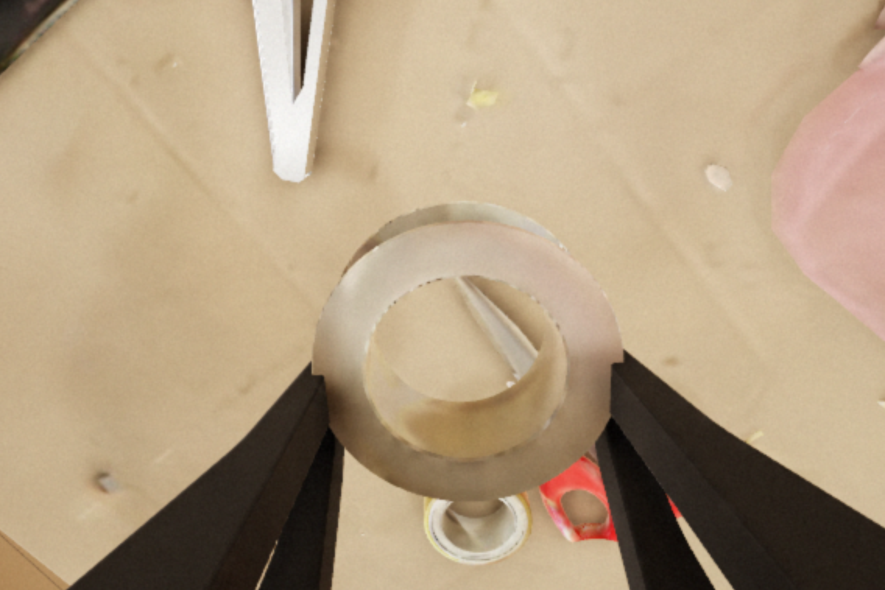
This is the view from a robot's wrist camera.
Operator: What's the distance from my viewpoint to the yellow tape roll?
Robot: about 265 mm
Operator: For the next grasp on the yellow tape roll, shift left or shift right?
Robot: right
